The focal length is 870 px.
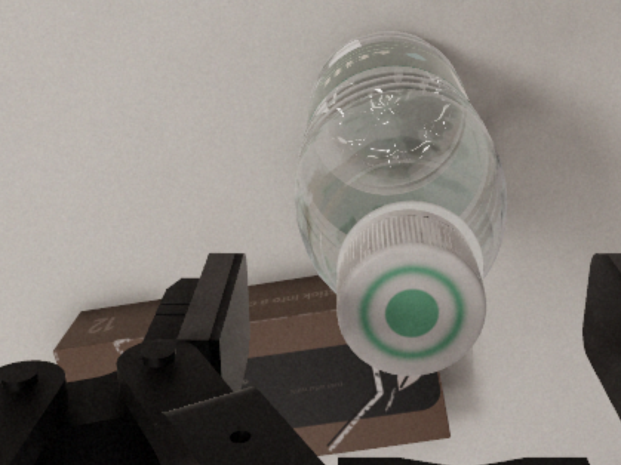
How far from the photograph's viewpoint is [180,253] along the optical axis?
0.365 m

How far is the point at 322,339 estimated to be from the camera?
0.338 meters

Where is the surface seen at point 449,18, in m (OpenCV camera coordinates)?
(0.052, -0.080, 0.324)

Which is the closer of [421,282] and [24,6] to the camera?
[421,282]

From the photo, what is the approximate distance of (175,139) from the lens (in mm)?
347

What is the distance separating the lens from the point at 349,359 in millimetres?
341

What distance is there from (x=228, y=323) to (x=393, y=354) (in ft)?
0.146

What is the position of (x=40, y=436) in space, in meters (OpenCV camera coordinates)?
(-0.035, 0.026, 0.114)

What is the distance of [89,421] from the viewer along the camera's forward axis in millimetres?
121

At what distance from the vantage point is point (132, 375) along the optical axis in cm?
12.3

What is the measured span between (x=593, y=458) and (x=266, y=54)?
0.235m

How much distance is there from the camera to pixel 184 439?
0.100 metres

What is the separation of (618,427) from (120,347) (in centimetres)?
22.3

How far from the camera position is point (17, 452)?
0.107 meters

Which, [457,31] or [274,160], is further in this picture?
[274,160]
